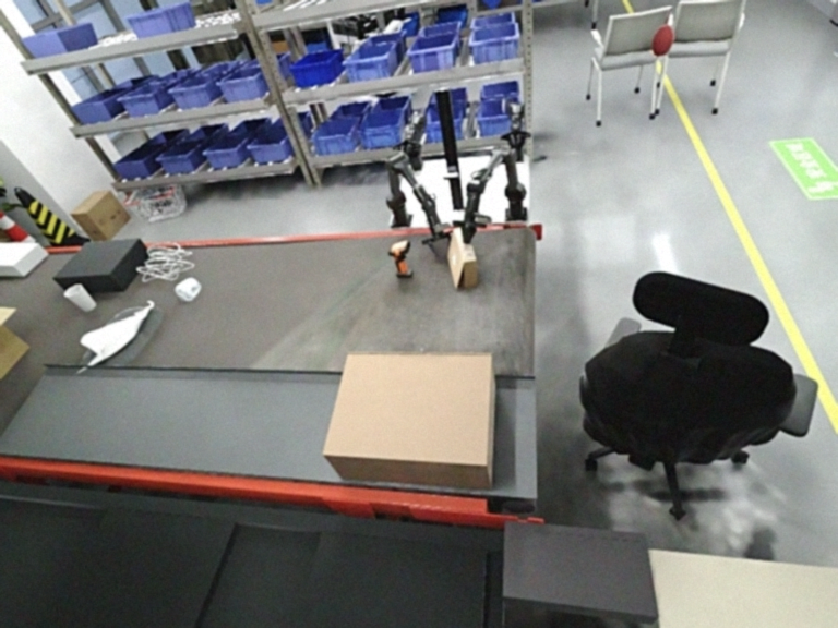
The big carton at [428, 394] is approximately 0.49 m in width.
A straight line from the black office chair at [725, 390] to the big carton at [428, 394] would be 0.79 m long.
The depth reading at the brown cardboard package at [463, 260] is 1.86 m.
